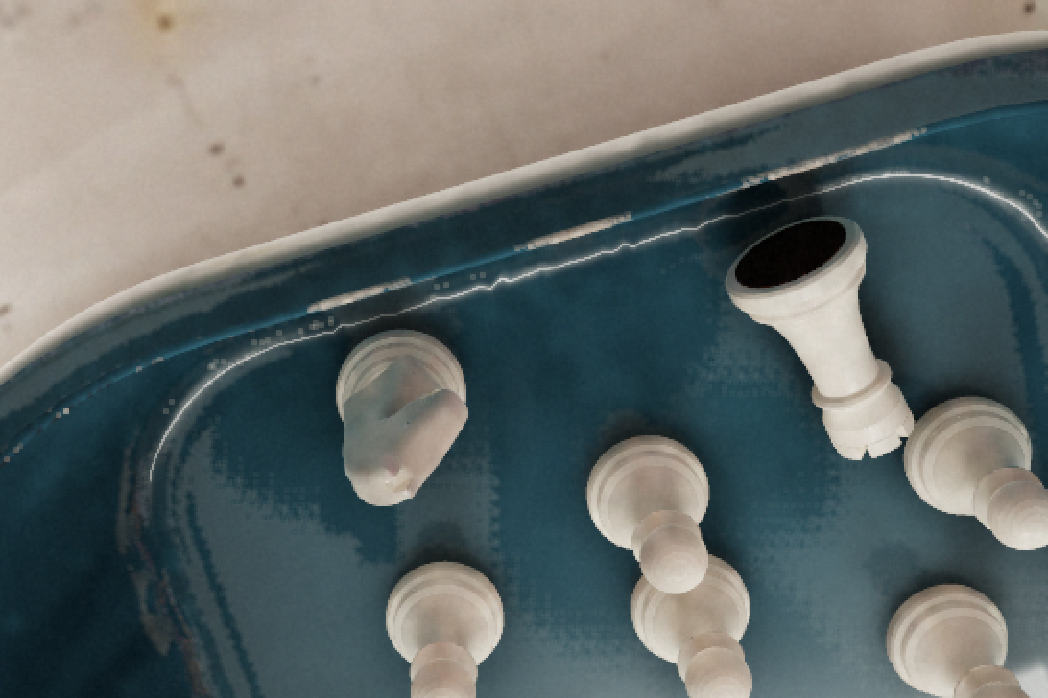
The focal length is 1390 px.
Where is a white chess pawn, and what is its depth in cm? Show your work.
Position in the image: (440, 624)
Edges: (403, 656), (502, 622)
Apparent span = √((502 − 403)² + (656 − 622)²) = 105 px
True span ≈ 1.4 cm
Depth = focal length × true span / apparent span = 1390 × 1.4 / 105 = 18.5 cm
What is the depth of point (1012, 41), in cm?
11.1
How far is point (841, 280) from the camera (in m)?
0.162
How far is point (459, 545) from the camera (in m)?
0.191
